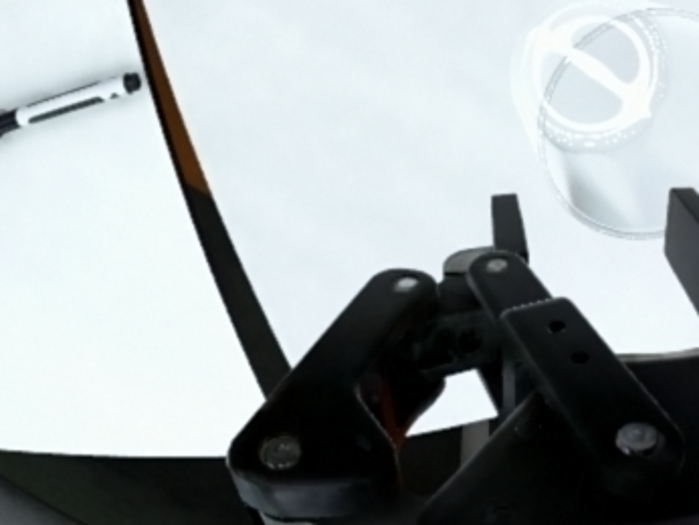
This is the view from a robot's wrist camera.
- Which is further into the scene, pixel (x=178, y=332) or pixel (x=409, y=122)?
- Pixel (x=178, y=332)
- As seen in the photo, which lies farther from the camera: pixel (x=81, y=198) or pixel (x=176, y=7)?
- Pixel (x=81, y=198)
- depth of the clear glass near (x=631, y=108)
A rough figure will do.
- 25 cm
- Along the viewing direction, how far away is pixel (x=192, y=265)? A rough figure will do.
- 33 cm
